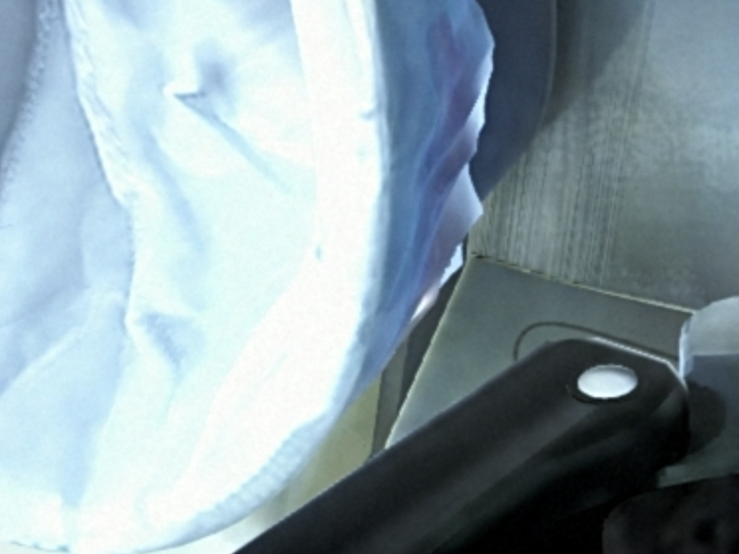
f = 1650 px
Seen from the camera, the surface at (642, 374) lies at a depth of 121 mm.
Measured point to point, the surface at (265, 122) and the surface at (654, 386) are 415 mm apart.
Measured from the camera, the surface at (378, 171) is 312 mm away.
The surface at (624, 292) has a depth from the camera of 604 mm.
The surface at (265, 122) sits 527 mm from the camera.
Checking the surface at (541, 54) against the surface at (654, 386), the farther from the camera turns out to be the surface at (541, 54).
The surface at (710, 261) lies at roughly 584 mm from the camera.
